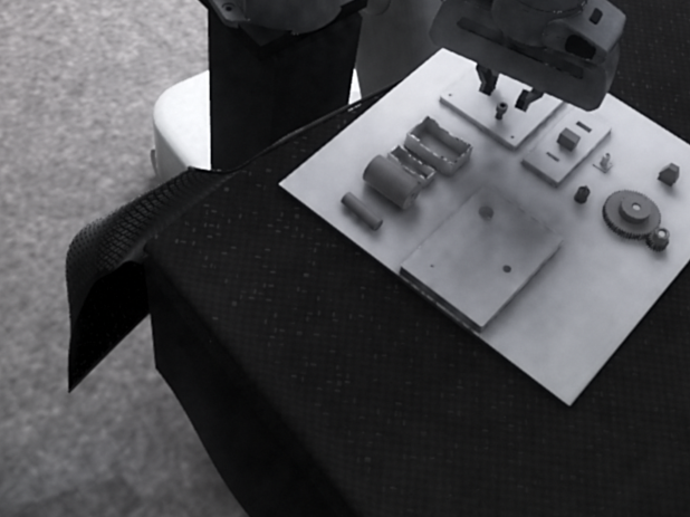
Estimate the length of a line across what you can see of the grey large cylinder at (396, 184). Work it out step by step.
Physical size: about 6.5 cm
Edge pixels: (367, 164), (416, 198)
Size in pixels = sqrt((416 - 367)^2 + (198 - 164)^2) = 60 px
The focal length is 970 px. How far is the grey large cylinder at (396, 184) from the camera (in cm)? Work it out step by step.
Distance = focal length * physical size / size in pixels = 970 * 6.5 / 60 = 105.1 cm
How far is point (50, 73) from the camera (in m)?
2.181
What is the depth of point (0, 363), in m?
1.788
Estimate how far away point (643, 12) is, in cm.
126.7
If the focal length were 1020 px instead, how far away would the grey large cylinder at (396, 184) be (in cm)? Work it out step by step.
Distance = focal length * physical size / size in pixels = 1020 * 6.5 / 60 = 110.5 cm
